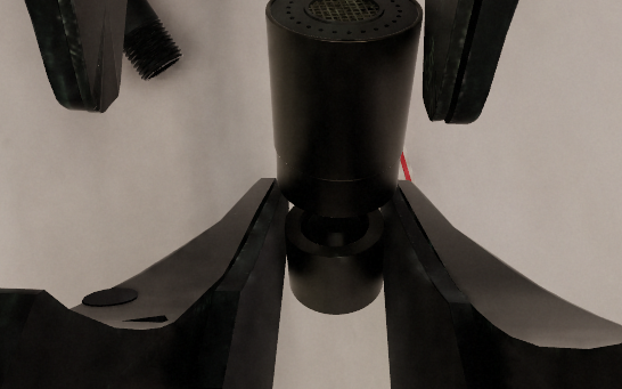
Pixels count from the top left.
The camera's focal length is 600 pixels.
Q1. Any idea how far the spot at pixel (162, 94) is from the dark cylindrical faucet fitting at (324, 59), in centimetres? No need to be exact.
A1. approx 17 centimetres

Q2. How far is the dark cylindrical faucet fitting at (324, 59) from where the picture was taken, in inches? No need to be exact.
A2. It's roughly 4 inches from the lens.

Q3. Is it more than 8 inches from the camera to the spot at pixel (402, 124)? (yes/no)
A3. No.

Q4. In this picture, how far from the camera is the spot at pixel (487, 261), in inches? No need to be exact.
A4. Approximately 4 inches.

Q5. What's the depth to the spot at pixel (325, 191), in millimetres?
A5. Maybe 119 millimetres.

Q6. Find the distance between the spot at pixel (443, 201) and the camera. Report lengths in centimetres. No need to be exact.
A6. Maybe 30 centimetres.

